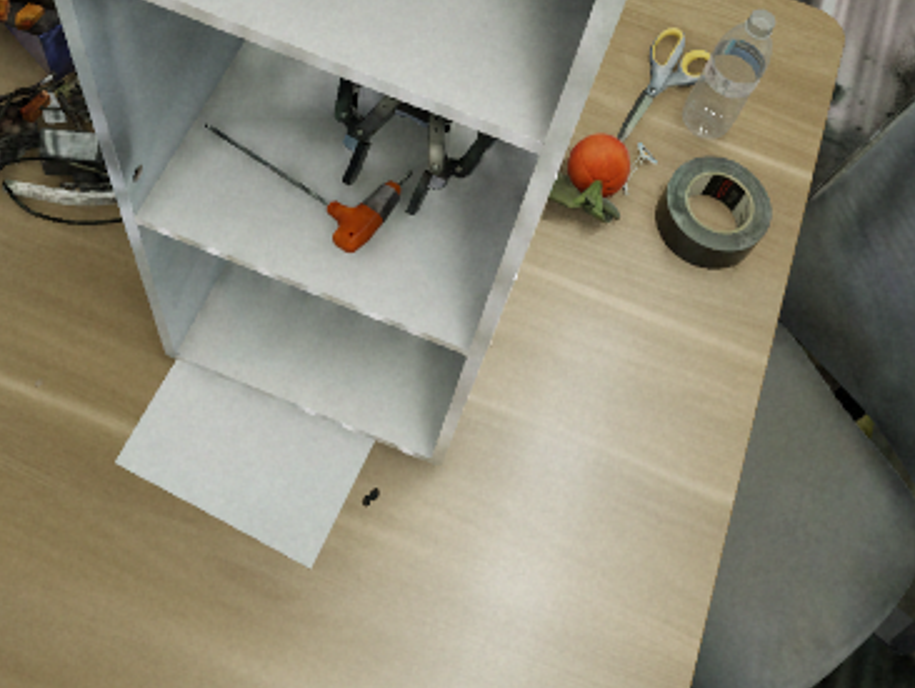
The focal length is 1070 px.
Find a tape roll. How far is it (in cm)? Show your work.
Location: (728, 246)
Opposite edges: (672, 172), (752, 252)
Size in pixels = √((752 - 672)² + (252 - 172)²) = 113 px
Actual size ≈ 13.1 cm
Depth = focal length · actual size / size in pixels = 1070 · 13.1 / 113 = 124.0 cm
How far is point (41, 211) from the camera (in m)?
1.179
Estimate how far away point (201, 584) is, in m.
1.023
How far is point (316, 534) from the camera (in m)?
1.059
